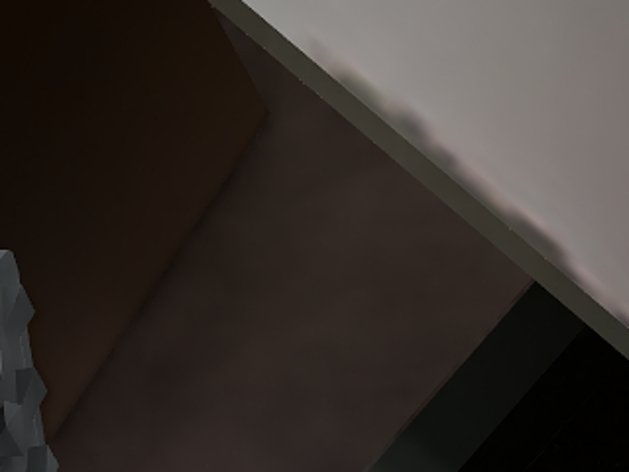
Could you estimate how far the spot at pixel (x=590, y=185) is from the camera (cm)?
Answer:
I'd say 11 centimetres.
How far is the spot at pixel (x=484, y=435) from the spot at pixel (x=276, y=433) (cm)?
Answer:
The distance is about 60 centimetres.
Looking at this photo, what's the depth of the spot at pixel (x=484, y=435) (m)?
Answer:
Maybe 0.26 metres.
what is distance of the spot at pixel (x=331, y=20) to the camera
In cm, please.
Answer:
11 centimetres or so.
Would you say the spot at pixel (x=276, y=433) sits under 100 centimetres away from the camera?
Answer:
yes
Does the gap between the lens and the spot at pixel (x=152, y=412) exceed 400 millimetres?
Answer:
yes
